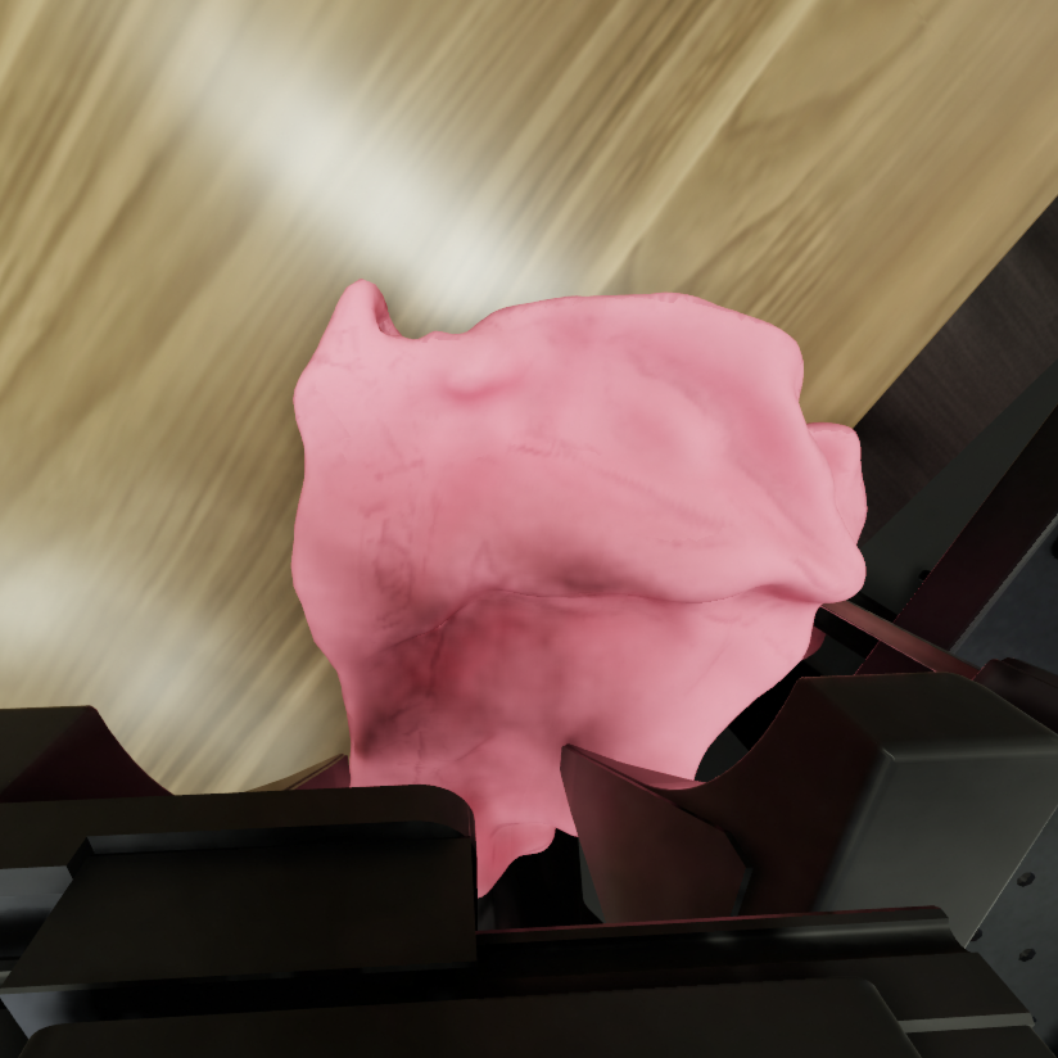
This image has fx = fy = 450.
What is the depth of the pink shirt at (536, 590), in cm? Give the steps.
Physical size: about 14.3 cm
Opposite edges: (294, 585), (851, 597)
Size in pixels = sqrt((851 - 294)^2 + (597 - 585)^2) = 557 px
Depth = focal length * physical size / size in pixels = 450 * 14.3 / 557 = 11.6 cm
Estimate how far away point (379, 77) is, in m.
0.132
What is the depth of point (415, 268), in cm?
14.5
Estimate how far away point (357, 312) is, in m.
0.131
